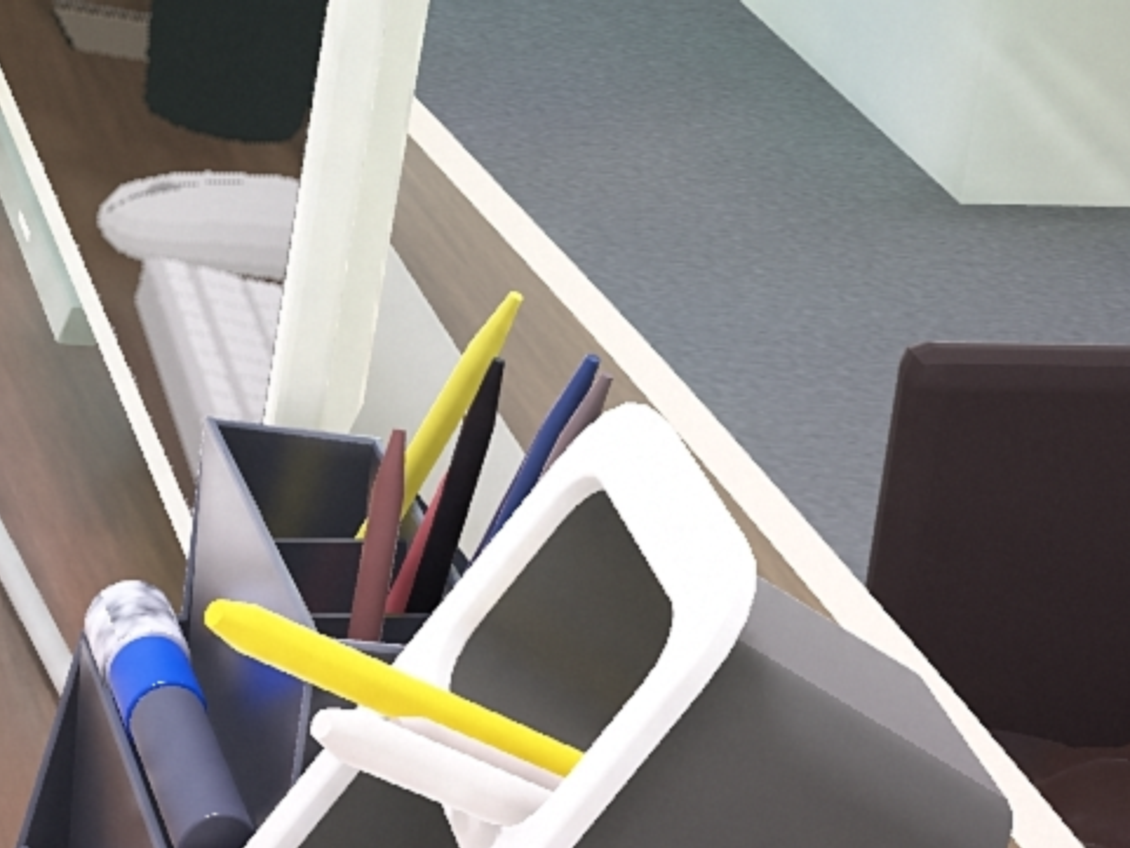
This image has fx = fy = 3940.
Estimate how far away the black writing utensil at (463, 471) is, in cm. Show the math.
True span ≈ 6.2 cm
Endpoints: (420, 613), (499, 357)
Apparent span = √((499 − 420)² + (613 − 357)²) = 268 px
Distance = focal length × true span / apparent span = 3940 × 6.2 / 268 = 91.1 cm
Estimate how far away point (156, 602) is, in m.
0.927
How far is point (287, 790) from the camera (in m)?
0.837
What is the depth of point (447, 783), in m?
0.728
